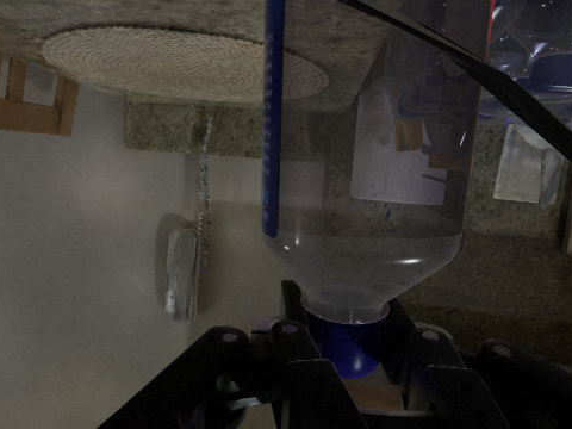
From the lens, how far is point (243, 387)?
11.8 cm

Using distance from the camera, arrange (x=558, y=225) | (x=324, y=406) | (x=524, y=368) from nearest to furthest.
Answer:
(x=324, y=406) → (x=524, y=368) → (x=558, y=225)

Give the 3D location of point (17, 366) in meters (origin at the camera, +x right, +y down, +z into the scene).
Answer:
(-0.681, 0.385, 0.965)

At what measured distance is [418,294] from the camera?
2.830ft

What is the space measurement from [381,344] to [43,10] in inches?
15.87

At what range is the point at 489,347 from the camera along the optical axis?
12.5 cm

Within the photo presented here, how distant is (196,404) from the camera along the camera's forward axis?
0.315 feet

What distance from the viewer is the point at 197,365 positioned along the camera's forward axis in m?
0.103

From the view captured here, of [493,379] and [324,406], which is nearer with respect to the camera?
[324,406]

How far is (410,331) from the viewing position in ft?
0.431

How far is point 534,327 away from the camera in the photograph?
85.3cm

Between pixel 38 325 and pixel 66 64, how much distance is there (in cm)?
70.5

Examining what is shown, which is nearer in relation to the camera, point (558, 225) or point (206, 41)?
point (206, 41)

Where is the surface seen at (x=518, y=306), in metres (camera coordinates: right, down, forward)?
(0.464, 0.186, 0.851)

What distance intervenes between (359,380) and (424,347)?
0.623 m

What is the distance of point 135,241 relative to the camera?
91.2 cm

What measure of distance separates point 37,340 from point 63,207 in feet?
1.125
